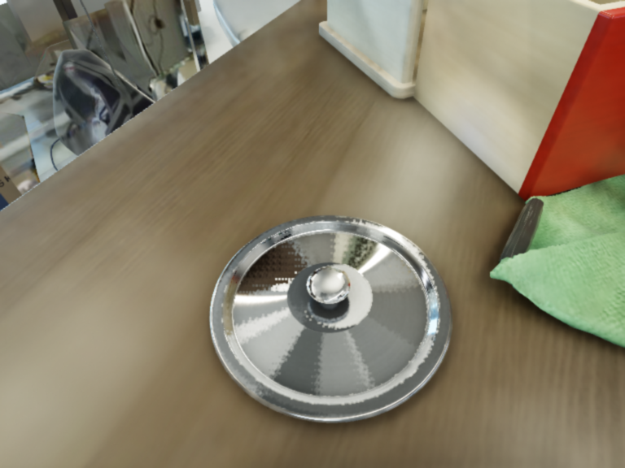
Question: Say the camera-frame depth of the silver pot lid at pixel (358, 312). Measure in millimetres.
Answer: 156 mm

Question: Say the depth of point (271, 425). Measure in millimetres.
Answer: 132 mm

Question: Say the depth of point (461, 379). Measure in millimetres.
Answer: 140 mm

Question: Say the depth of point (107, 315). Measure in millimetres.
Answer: 165 mm

